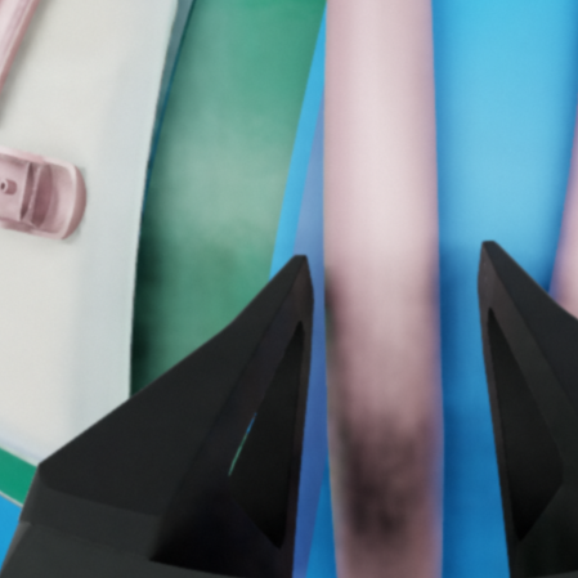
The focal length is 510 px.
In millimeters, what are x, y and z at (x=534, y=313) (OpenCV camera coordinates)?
(37, 5, 73)

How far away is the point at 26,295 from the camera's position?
182 mm

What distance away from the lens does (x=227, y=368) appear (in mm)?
75

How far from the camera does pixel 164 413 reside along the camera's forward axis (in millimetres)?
66

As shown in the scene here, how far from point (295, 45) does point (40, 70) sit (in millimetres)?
105

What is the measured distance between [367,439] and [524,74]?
0.100 m

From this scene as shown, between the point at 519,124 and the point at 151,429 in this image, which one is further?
the point at 519,124

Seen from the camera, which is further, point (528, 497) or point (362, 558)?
point (362, 558)

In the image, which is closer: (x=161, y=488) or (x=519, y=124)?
(x=161, y=488)

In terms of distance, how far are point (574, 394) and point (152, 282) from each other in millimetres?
167

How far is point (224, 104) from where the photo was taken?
0.605 ft

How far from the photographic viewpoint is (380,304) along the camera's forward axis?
0.361ft

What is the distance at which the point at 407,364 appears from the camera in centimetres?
11.2

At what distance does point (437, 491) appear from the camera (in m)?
0.119

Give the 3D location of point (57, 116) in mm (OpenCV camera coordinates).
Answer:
(-90, -58, 173)

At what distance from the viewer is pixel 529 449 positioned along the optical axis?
0.293ft

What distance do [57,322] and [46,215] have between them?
3.8cm

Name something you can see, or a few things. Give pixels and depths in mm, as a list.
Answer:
- pink rod (393, 282): 109 mm
